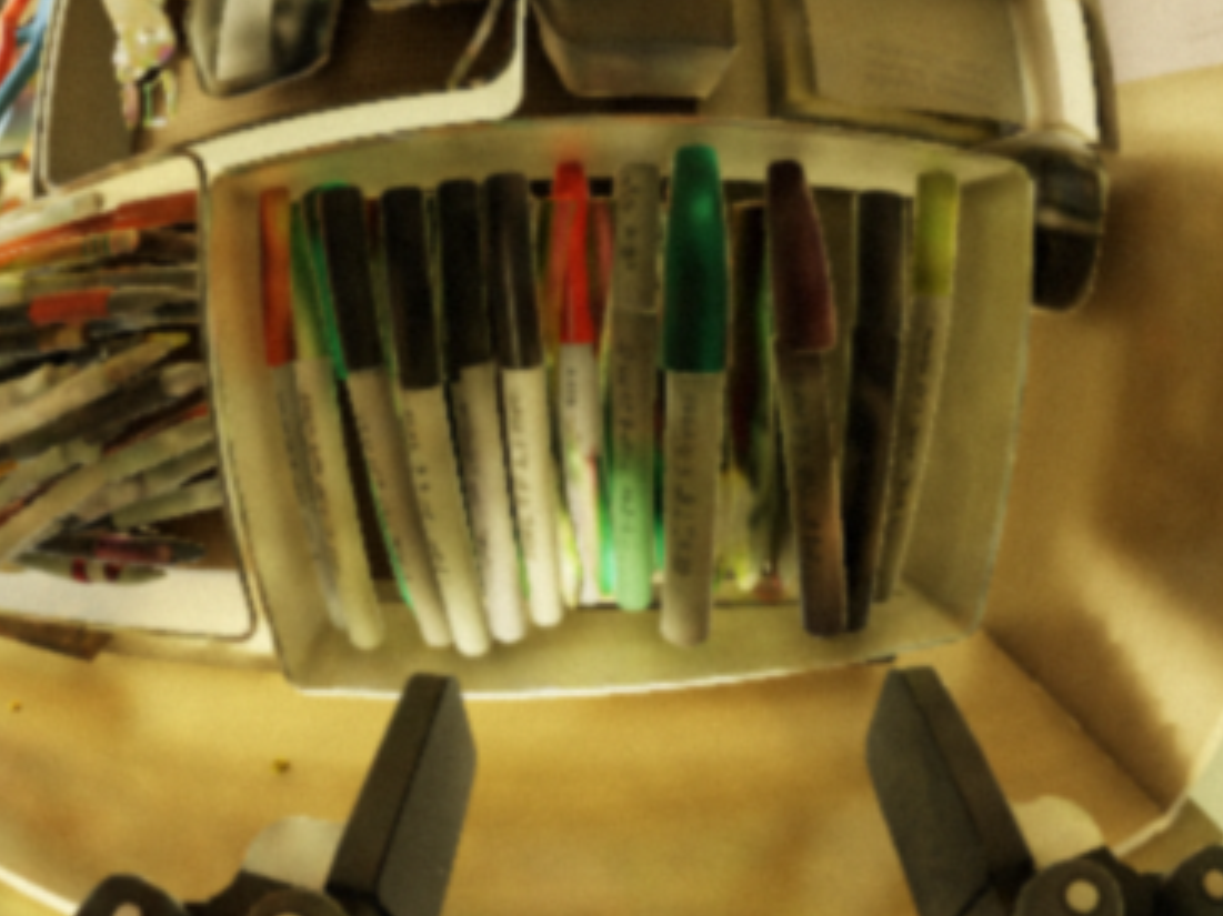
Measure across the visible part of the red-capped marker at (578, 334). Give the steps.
Physical span ≈ 8.2 cm
Endpoints: (573, 160), (582, 449)
Span in pixels = √((582 - 573)² + (449 - 160)²) = 289 px
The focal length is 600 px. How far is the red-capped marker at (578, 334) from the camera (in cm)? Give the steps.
Depth = focal length · physical span / span in pixels = 600 · 8.2 / 289 = 17.0 cm
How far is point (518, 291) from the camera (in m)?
0.146
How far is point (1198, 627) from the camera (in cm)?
12.4
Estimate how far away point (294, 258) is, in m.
0.141
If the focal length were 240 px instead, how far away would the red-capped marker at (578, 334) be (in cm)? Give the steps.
Depth = focal length · physical span / span in pixels = 240 · 8.2 / 289 = 6.8 cm
